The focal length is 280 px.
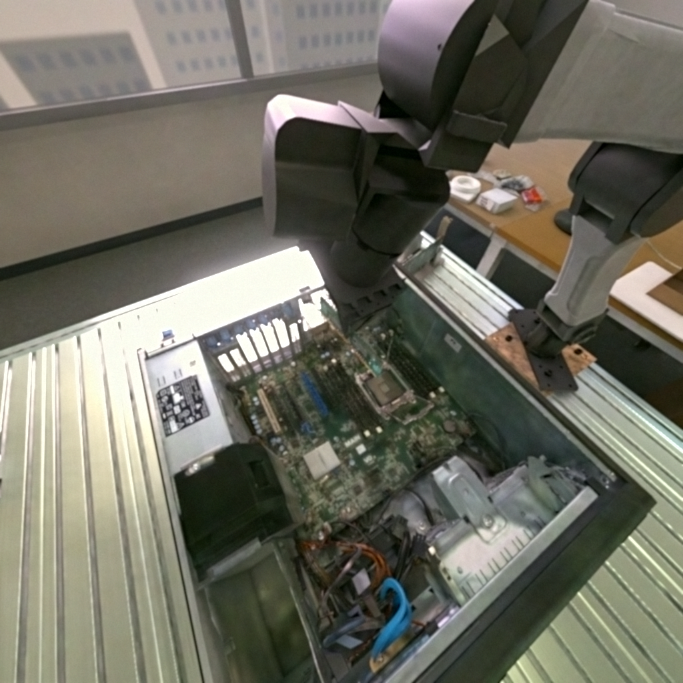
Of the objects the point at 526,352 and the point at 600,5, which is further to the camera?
the point at 526,352

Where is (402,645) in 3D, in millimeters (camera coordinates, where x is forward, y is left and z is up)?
(253, -56, -280)

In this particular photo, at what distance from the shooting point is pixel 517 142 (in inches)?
6.37

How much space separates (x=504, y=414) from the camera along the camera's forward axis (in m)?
0.390

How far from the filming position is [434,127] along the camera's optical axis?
0.452 ft

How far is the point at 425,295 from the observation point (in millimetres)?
428

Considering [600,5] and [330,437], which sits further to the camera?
[330,437]

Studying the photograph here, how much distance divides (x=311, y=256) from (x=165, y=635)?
0.486 m

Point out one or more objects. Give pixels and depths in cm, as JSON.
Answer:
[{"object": "small box", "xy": [495, 198], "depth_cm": 100.7}]

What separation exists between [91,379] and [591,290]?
85.0 centimetres

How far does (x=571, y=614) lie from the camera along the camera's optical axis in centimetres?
35.0

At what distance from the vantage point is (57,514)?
411mm

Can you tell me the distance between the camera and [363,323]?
31.6cm

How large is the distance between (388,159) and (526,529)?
397mm

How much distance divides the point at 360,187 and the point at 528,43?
93mm

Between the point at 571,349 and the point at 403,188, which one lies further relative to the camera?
the point at 571,349

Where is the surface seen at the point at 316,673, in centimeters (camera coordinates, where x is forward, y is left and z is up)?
(27.6, 2.5, -33.3)

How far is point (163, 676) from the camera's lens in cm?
31.9
